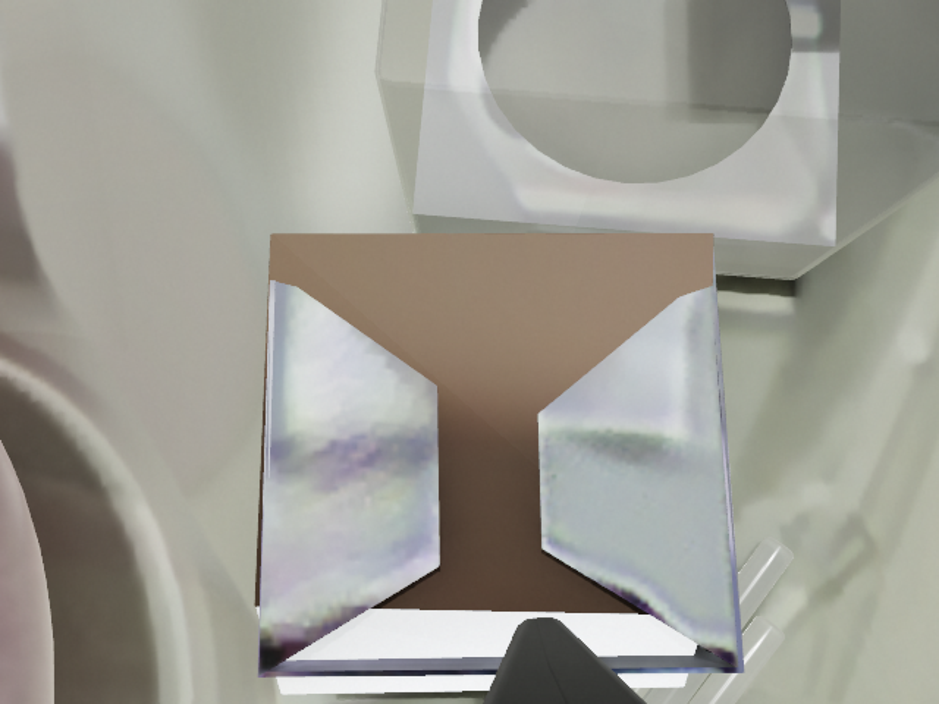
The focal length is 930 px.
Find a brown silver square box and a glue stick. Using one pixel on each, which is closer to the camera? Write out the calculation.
Brown silver square box: at (518, 452), depth ≈ 14.9 cm
Glue stick: at (762, 575), depth ≈ 20.3 cm
Comparison: 14.9 < 20.3
Closer to the camera: brown silver square box
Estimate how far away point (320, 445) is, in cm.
14.7
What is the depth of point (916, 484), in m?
0.22
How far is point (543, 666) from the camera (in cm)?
8.1
